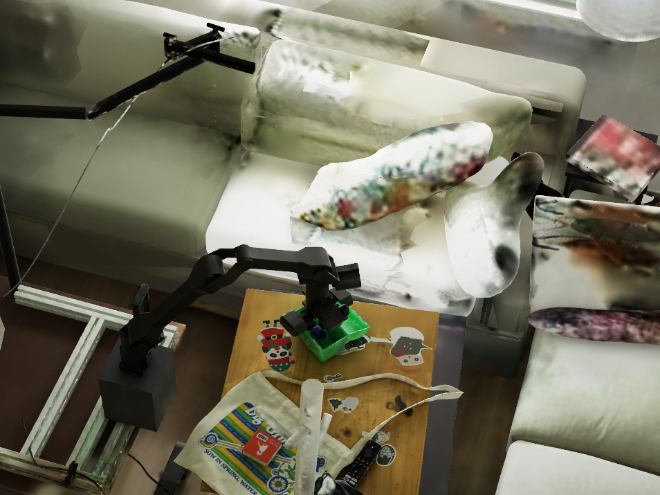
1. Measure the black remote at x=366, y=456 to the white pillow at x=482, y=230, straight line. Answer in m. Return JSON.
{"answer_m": 1.13}
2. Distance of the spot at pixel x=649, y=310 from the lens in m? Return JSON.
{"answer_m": 4.20}
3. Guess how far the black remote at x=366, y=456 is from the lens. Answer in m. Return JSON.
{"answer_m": 3.27}
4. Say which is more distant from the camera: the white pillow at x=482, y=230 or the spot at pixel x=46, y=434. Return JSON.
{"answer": "white pillow at x=482, y=230"}
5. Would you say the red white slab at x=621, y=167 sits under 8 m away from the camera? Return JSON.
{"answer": true}
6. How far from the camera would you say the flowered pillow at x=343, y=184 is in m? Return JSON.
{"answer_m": 4.40}
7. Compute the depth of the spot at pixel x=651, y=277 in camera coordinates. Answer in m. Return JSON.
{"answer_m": 4.17}
